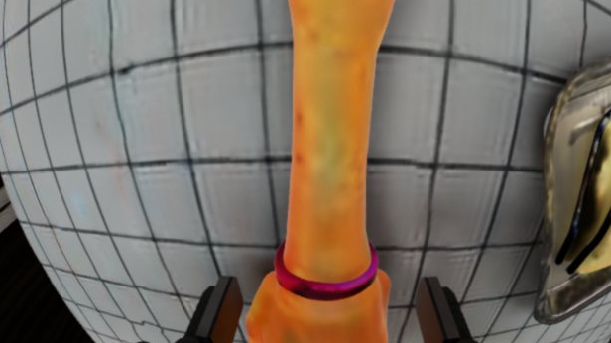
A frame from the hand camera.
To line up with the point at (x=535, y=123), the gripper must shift right.
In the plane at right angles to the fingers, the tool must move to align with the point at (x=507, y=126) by 8.2 centimetres right and 7.5 centimetres up.
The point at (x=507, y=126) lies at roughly 11.2 centimetres from the camera.
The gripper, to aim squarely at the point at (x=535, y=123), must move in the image up.
